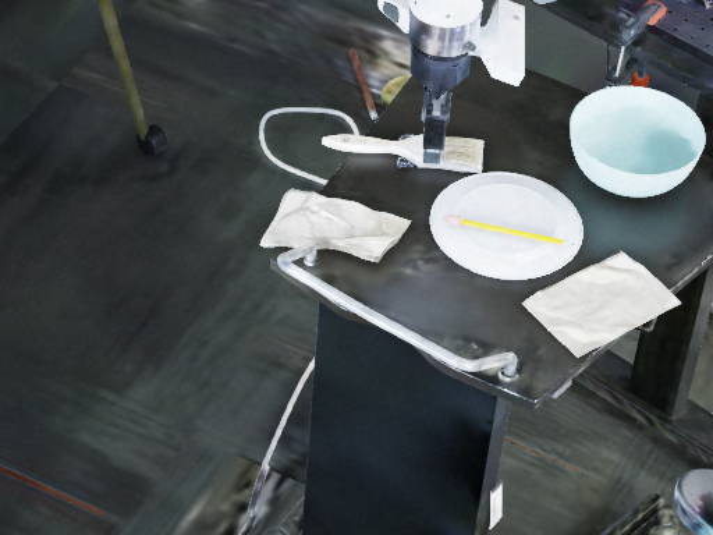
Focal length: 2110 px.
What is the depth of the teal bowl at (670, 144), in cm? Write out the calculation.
Actual size ≈ 17.5 cm
Edge pixels: (570, 141), (704, 141)
Size in the image = 704 - 570 = 134 px
Distance = focal length · actual size / size in the image = 2110 · 17.5 / 134 = 275.6 cm
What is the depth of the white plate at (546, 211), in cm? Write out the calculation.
Actual size ≈ 18.9 cm
Edge pixels: (430, 225), (581, 225)
Size in the image = 581 - 430 = 151 px
Distance = focal length · actual size / size in the image = 2110 · 18.9 / 151 = 264.1 cm
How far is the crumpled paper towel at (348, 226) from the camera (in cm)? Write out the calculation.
Actual size ≈ 16.0 cm
Edge pixels: (276, 216), (402, 234)
Size in the image = √((402 - 276)² + (234 - 216)²) = 127 px
Distance = focal length · actual size / size in the image = 2110 · 16.0 / 127 = 265.8 cm
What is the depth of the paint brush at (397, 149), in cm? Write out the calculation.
Actual size ≈ 20.4 cm
Edge pixels: (323, 143), (482, 156)
Size in the image = √((482 - 323)² + (156 - 143)²) = 160 px
Distance = focal length · actual size / size in the image = 2110 · 20.4 / 160 = 269.0 cm
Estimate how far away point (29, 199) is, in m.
3.608
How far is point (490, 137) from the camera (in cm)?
273.3
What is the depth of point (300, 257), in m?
2.483
